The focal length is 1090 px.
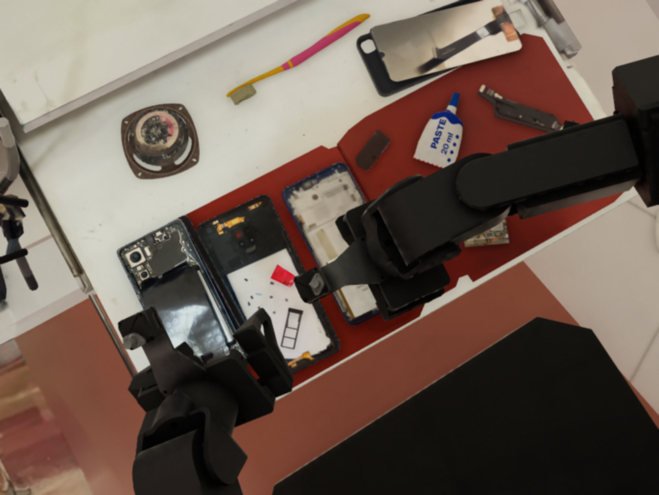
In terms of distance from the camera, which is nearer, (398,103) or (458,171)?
(458,171)

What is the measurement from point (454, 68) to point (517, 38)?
7.5cm

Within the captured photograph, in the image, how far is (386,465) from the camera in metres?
1.650

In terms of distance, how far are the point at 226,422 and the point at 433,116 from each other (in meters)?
0.436

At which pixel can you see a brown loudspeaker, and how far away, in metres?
[167,129], 1.127 metres

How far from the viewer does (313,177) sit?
1150 mm

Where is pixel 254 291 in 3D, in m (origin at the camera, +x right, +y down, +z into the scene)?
(-0.077, 0.045, 1.126)

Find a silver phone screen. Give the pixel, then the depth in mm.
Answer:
(443, 33), 1184 mm

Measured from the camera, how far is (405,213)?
0.921 m

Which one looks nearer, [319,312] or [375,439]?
[319,312]

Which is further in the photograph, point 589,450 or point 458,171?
point 589,450

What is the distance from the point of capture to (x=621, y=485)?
166.1 centimetres

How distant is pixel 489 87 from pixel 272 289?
1.056ft

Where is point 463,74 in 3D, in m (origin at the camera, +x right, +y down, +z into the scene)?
(0.146, -0.188, 1.187)

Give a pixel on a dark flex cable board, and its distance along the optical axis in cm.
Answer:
(547,122), 117.7 cm

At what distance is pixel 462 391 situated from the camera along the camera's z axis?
167.8cm

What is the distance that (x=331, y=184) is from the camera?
1.150 metres

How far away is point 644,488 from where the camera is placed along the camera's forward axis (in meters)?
1.662

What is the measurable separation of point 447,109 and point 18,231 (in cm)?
48.9

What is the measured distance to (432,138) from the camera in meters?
1.154
